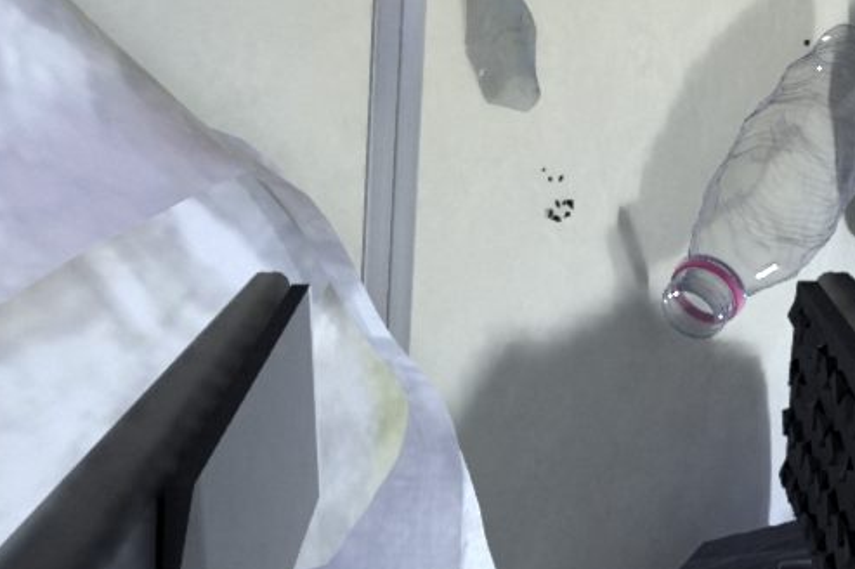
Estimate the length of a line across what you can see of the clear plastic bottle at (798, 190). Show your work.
True size: about 5.5 cm
Edge pixels: (733, 144), (839, 219)
Size in the image = sqrt((839 - 733)^2 + (219 - 144)^2) = 130 px
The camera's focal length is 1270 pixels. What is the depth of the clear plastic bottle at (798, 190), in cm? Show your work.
Depth = focal length * true size / size in the image = 1270 * 5.5 / 130 = 53.7 cm
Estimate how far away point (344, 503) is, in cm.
35.2
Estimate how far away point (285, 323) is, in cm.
12.2
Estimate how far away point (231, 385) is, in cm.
10.6
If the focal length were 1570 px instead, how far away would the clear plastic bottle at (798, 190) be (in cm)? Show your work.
Depth = focal length * true size / size in the image = 1570 * 5.5 / 130 = 66.4 cm
